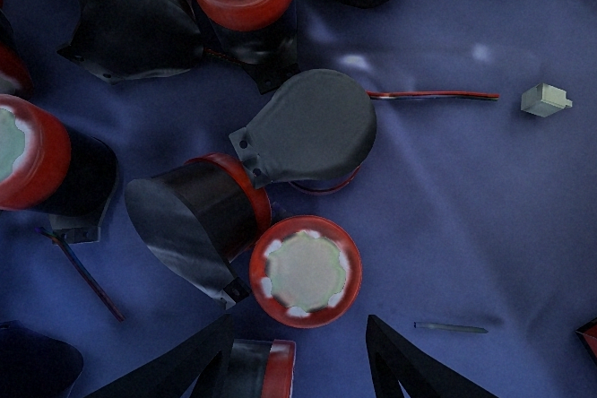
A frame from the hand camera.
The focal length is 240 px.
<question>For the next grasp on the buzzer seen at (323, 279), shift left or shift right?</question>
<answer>right</answer>
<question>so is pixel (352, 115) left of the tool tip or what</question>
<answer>nope</answer>
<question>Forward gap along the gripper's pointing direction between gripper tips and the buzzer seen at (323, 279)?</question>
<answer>9 mm</answer>
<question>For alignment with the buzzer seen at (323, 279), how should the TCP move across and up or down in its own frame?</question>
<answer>right: 10 mm; up: 18 mm</answer>
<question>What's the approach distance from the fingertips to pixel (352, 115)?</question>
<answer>37 mm</answer>
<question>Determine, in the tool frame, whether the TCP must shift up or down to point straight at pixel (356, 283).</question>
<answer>up</answer>
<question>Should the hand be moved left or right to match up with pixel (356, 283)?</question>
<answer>right</answer>
